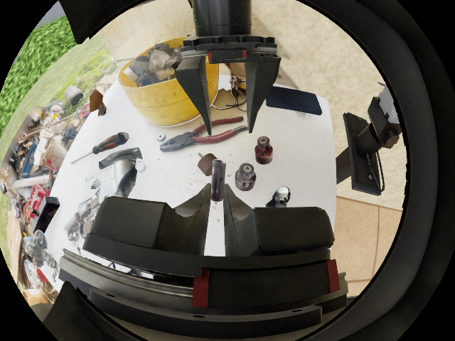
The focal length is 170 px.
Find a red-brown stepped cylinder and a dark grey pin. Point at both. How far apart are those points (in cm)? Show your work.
Red-brown stepped cylinder: pixel (260, 150), depth ≈ 29.4 cm
Dark grey pin: pixel (218, 180), depth ≈ 14.3 cm
Gap across the image ≈ 8.0 cm
Depth gap = 29.4 - 14.3 = 15.1 cm
Total distance = sqrt(gap across the image^2 + depth gap^2) = sqrt(8.0^2 + 15.1^2) = 17.1 cm
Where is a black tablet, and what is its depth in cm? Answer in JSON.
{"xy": [286, 99], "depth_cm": 38.3}
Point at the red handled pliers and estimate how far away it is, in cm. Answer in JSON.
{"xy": [184, 139], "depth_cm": 33.1}
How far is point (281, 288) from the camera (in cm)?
2.5
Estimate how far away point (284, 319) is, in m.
0.020
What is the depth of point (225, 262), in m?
0.027
